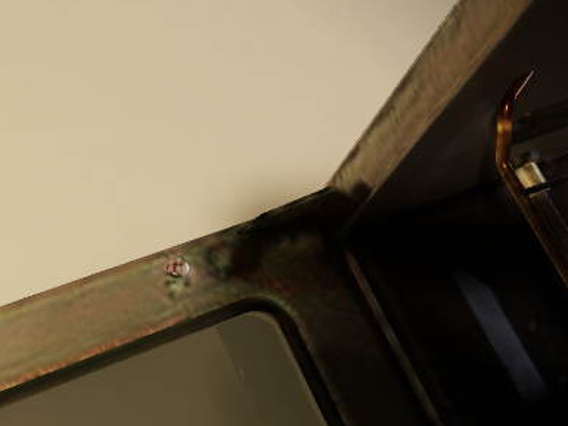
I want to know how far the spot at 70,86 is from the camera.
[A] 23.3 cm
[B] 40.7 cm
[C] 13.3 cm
[B] 40.7 cm

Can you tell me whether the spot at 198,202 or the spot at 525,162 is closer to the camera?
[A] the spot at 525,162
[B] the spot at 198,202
[A] the spot at 525,162

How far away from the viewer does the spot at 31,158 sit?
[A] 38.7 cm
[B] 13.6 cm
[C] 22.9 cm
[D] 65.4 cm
[A] 38.7 cm

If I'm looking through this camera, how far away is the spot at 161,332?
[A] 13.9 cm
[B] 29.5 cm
[B] 29.5 cm

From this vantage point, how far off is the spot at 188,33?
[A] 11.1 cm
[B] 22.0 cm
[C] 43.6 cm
[C] 43.6 cm

